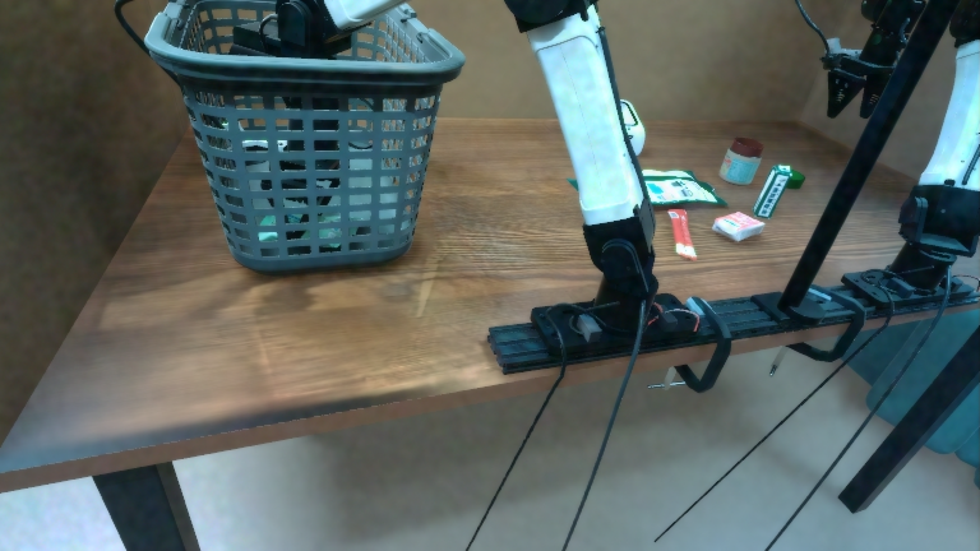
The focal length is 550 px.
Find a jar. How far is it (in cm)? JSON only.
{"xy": [744, 157], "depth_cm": 109.5}
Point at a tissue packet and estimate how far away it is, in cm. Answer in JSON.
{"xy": [749, 226], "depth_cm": 90.9}
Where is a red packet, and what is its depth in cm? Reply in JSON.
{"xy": [679, 221], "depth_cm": 93.5}
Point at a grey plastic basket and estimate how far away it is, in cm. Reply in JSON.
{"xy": [223, 75], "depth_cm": 48.4}
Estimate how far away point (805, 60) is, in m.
1.494
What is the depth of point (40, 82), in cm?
55.4
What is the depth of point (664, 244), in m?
0.888
